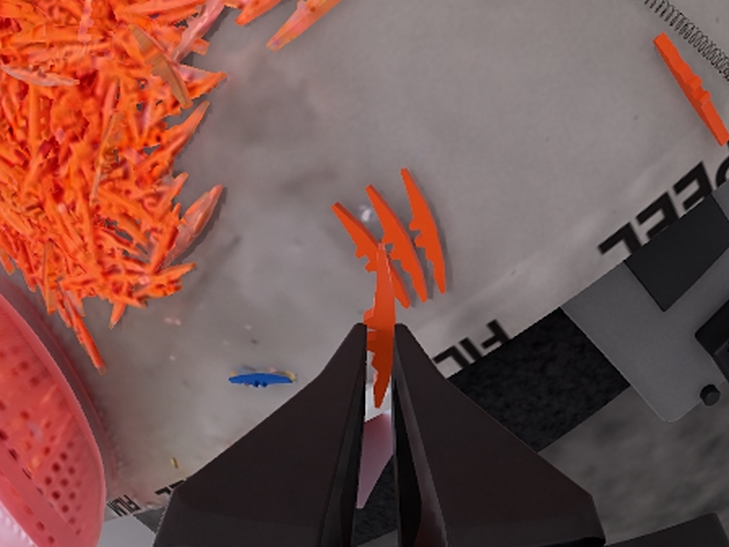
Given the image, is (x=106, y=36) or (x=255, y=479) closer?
(x=255, y=479)

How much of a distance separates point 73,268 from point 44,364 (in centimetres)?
7.2

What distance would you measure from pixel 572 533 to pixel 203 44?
0.604ft

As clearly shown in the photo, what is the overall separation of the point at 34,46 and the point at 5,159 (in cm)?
5.6

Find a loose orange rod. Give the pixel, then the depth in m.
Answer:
(382, 309), 0.110 m

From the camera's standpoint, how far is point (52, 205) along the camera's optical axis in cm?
17.3

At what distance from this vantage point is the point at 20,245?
0.207 m

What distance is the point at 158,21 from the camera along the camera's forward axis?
141 mm

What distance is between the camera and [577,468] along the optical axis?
3.423ft

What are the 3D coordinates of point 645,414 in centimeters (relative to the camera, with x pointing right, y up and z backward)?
(73.7, -39.7, -94.3)

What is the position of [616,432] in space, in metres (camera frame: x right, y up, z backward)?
(0.668, -0.447, -0.978)

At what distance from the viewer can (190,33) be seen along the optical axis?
143mm

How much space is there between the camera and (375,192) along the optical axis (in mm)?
154

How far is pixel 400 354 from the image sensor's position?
0.301 ft

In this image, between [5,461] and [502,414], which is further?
[502,414]

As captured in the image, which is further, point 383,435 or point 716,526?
point 383,435

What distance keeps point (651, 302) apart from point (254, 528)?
2.600 ft

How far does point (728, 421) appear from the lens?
35.39 inches
